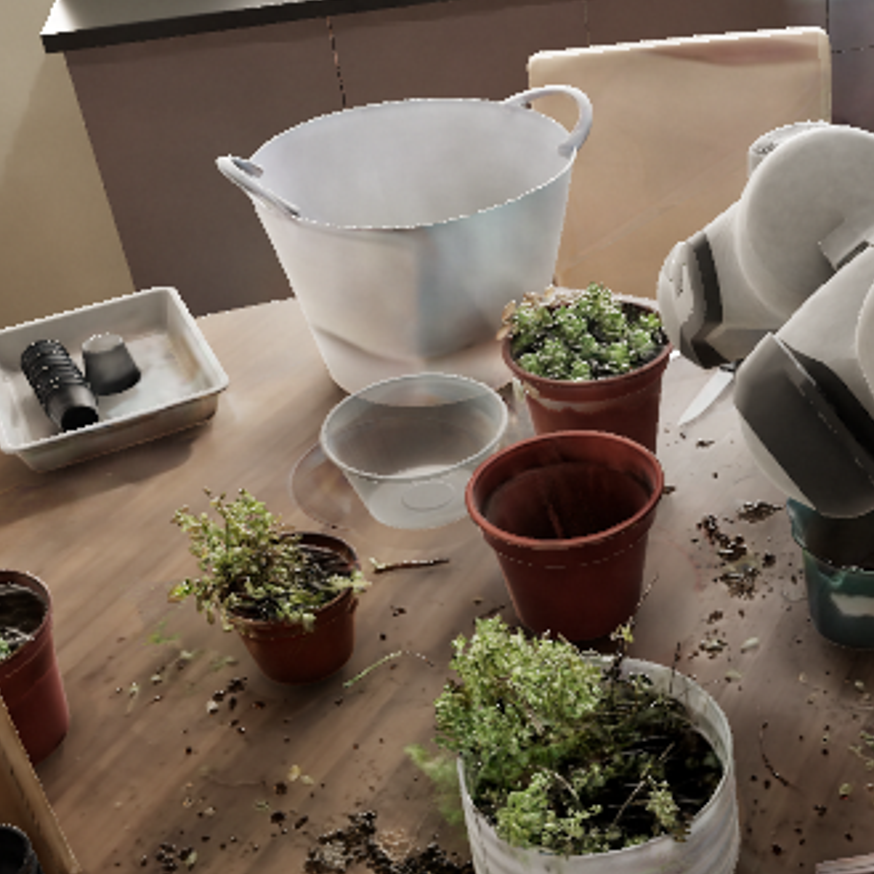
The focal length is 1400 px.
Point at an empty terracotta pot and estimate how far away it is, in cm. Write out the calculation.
Location: (596, 537)
Edges: (481, 535), (647, 535)
Apparent span = 647 − 481 = 166 px
Physical span ≈ 12.2 cm
Distance = focal length × physical span ÷ apparent span = 1400 × 12.2 ÷ 166 = 102.9 cm
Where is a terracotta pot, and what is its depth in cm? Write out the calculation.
Location: (301, 614)
Edges: (188, 549), (355, 634)
Apparent span = √((355 − 188)² + (634 − 549)²) = 187 px
Physical span ≈ 14.1 cm
Distance = focal length × physical span ÷ apparent span = 1400 × 14.1 ÷ 187 = 105.6 cm
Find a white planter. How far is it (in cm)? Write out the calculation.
Location: (583, 779)
Edges: (465, 817), (730, 728)
Apparent span = √((730 − 465)² + (817 − 728)²) = 280 px
Physical span ≈ 17.4 cm
Distance = focal length × physical span ÷ apparent span = 1400 × 17.4 ÷ 280 = 87.0 cm
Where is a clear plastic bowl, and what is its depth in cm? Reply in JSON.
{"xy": [423, 444], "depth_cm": 128.6}
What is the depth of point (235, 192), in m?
2.279
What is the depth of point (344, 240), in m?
1.225
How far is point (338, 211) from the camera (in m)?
1.469
